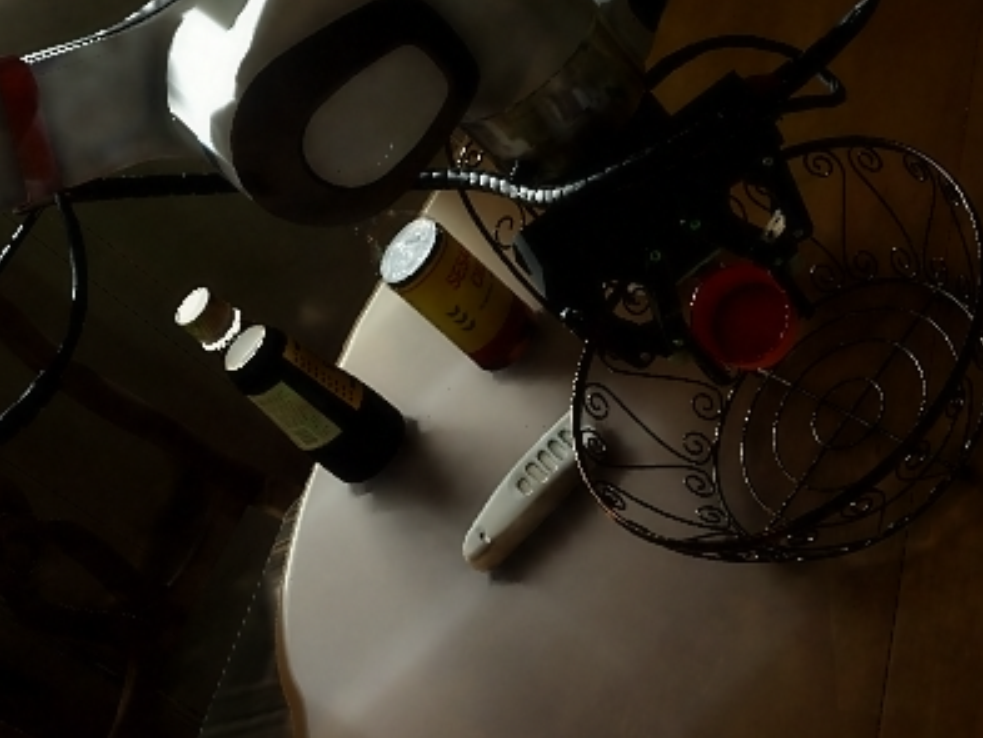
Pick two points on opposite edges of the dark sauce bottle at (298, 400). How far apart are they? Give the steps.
Physical size: about 6.0 cm
Endpoints: (279, 424), (330, 363)
Size in pixels = sqrt((330 - 279)^2 + (424 - 363)^2) = 80 px
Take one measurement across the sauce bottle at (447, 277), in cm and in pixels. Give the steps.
Physical size: about 5.9 cm
Endpoints: (418, 310), (470, 252)
Size in pixels = sqrt((470 - 418)^2 + (310 - 252)^2) = 78 px
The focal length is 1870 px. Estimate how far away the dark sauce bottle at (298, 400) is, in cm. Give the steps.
Distance from the camera = focal length * physical size / size in pixels = 1870 * 6.0 / 80 = 140.2 cm
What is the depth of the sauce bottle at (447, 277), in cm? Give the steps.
Distance from the camera = focal length * physical size / size in pixels = 1870 * 5.9 / 78 = 141.4 cm
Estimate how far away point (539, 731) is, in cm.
122.8
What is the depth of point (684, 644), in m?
1.207
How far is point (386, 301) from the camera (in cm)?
163.9
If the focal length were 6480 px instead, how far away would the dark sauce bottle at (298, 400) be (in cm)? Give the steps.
Distance from the camera = focal length * physical size / size in pixels = 6480 * 6.0 / 80 = 486.0 cm
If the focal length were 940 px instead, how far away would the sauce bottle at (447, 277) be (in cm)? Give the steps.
Distance from the camera = focal length * physical size / size in pixels = 940 * 5.9 / 78 = 71.1 cm
